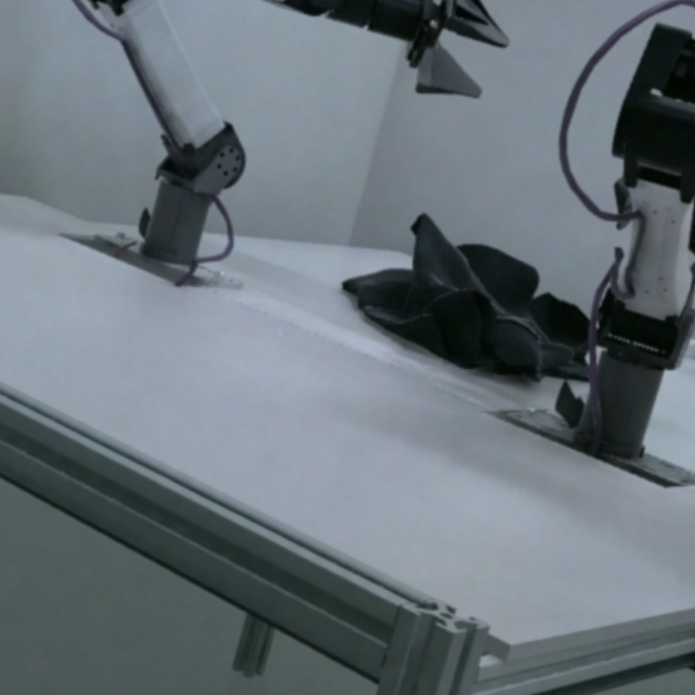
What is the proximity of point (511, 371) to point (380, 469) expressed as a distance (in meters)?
0.564

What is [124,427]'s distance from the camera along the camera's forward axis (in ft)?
4.384

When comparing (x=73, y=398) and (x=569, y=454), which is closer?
(x=73, y=398)

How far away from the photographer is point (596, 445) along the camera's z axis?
1711 millimetres

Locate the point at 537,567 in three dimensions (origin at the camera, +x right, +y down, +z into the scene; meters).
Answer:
(0.132, 0.153, 1.268)

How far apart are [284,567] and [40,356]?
452mm

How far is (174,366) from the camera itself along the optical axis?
1.583m

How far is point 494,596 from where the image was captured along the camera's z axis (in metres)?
1.175

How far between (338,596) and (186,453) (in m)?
0.265

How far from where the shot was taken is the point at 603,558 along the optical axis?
133.9 cm

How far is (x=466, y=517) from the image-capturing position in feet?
4.430

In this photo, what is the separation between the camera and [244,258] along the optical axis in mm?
2339

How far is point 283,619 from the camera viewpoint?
3.852 ft

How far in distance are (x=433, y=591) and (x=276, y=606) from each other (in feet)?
0.344

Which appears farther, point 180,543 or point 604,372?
point 604,372

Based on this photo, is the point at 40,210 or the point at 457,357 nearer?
the point at 457,357

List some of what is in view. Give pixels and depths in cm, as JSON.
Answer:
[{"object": "black trousers", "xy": [476, 283], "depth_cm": 222.0}]

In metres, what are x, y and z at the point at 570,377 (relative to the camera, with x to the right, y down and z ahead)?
(0.253, 0.034, 2.071)
